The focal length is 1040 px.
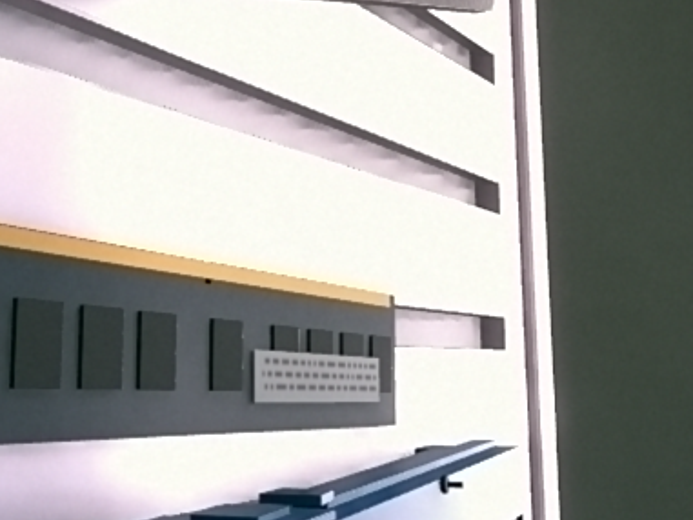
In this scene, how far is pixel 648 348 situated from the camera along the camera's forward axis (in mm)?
1489

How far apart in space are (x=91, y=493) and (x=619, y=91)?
147.7 centimetres

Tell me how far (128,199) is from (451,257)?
5.07 inches

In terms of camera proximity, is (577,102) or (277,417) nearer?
(277,417)

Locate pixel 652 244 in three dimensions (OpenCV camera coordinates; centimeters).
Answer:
(43.0, -2.2, 149.8)

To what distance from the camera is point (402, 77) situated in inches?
10.32

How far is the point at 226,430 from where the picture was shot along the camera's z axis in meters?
0.183

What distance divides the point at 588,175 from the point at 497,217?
128.5 cm

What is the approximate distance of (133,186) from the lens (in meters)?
0.170

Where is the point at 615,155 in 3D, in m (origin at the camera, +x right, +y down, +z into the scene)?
(0.390, -0.152, 1.535)

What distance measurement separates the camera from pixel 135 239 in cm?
16.9

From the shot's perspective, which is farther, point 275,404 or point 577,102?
point 577,102

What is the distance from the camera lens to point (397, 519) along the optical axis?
0.169 metres

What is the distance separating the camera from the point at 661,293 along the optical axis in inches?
58.51

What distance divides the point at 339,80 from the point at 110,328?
0.320ft

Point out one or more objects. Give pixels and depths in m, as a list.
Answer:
- memory module [120,366]: 0.159 m

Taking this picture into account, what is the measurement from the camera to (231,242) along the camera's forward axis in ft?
0.633
